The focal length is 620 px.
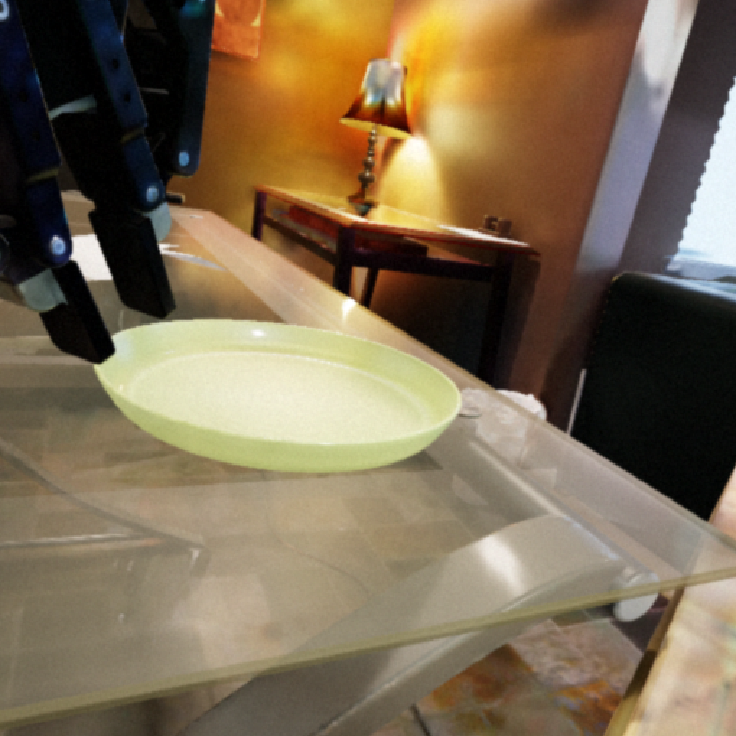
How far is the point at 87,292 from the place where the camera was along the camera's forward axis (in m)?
0.194

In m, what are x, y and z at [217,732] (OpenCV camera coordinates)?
(-0.056, 0.135, 0.223)

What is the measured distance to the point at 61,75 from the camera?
0.169 m

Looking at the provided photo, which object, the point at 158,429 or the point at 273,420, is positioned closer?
the point at 158,429

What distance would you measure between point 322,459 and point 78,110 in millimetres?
144

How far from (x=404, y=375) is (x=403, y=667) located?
19.5 cm

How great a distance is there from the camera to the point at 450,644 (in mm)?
223

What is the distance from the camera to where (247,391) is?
1.097 ft

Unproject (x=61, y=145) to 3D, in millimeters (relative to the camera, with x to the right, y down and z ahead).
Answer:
(-94, -68, 197)

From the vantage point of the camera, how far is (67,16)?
0.163m

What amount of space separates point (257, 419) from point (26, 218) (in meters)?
0.152

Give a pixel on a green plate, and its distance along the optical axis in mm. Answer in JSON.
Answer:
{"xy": [205, 400], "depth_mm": 313}

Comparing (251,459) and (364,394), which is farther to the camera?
(364,394)

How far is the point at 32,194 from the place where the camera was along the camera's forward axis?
167 mm

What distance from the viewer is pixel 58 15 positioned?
164mm

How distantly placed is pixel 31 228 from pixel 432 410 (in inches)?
8.82

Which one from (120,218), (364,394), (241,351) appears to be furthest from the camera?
(241,351)

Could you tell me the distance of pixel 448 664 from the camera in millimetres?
224
